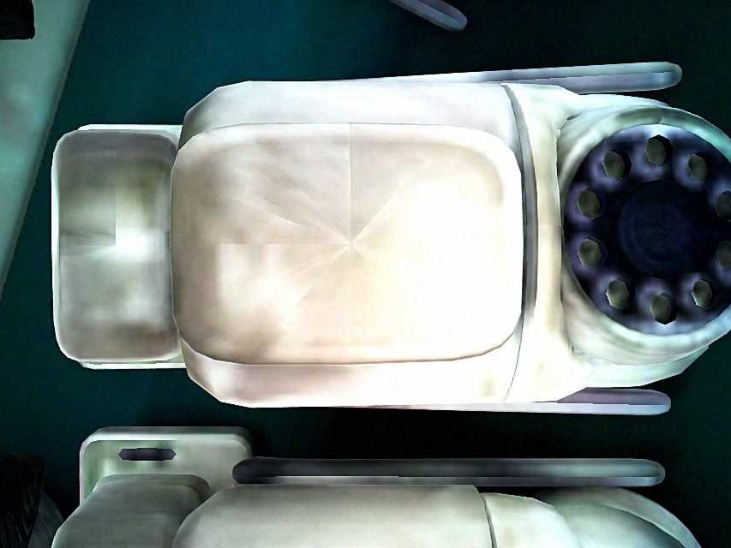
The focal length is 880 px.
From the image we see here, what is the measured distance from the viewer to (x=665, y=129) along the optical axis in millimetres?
201

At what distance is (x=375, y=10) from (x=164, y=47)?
0.284ft

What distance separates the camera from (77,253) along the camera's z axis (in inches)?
7.57

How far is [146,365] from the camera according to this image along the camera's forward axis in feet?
0.99

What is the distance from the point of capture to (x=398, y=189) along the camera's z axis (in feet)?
0.60

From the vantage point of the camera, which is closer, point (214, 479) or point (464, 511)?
point (464, 511)

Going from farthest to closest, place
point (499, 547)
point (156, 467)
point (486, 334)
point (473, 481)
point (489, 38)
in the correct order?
point (156, 467), point (489, 38), point (473, 481), point (499, 547), point (486, 334)

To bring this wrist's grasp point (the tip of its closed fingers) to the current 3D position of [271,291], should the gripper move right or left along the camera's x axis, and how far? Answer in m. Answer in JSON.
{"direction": "right", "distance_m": 0.051}

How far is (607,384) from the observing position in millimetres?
216

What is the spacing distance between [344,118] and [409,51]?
0.10m

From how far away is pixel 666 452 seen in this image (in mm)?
262

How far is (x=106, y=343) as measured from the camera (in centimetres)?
20.6

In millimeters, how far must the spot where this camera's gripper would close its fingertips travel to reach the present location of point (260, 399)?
60

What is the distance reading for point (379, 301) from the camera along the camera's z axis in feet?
0.60

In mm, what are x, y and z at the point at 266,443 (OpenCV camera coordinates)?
(-36, 61, 317)

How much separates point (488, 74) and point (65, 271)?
0.12 meters

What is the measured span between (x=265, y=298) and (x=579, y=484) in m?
0.11

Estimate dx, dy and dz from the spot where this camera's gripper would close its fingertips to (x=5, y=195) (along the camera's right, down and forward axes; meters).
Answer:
(-0.078, -0.027, 0.166)

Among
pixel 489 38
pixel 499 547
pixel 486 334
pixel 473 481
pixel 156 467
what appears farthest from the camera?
pixel 156 467

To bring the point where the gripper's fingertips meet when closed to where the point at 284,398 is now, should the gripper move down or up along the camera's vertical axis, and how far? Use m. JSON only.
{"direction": "down", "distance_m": 0.036}

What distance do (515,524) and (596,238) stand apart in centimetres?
7.3

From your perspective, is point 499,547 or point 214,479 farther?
point 214,479

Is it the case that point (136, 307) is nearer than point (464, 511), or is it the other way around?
point (136, 307)

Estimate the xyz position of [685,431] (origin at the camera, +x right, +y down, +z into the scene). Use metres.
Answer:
(0.095, 0.047, 0.260)

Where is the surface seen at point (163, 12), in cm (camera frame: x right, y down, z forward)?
(-7.6, -9.8, 33.0)

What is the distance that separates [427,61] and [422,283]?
128mm

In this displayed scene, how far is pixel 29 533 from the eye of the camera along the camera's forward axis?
6.68 inches
